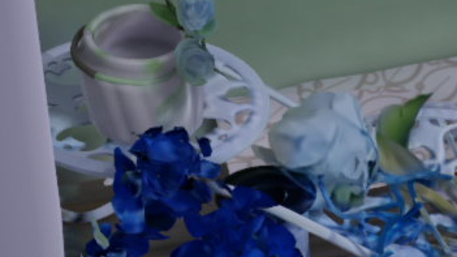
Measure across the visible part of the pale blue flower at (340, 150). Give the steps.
True size ≈ 13.5 cm
Edge pixels: (253, 152), (408, 150)
Apparent size = √((408 - 253)² + (152 - 150)²) = 155 px
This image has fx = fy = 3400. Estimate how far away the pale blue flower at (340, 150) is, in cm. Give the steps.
Distance = focal length · true size / apparent size = 3400 · 13.5 / 155 = 296.1 cm
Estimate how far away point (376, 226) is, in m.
2.83
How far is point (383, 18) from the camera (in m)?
3.01
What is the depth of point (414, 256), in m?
2.79
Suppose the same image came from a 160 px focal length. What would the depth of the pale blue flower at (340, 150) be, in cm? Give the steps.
Distance = focal length · true size / apparent size = 160 · 13.5 / 155 = 13.9 cm
